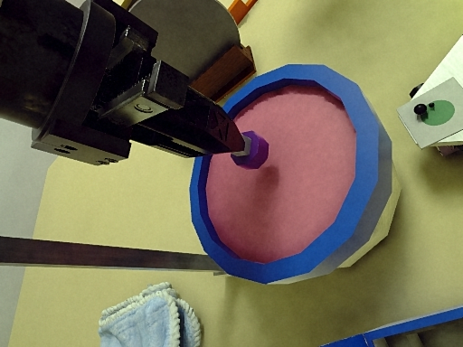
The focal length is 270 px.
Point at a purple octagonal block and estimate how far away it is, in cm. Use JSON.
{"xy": [254, 161], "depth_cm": 17.9}
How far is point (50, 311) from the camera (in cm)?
62.2
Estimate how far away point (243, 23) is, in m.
0.407
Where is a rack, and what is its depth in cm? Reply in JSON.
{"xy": [239, 68], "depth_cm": 36.4}
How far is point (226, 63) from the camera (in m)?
0.355
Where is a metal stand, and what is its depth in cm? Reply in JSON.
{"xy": [179, 262], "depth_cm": 23.0}
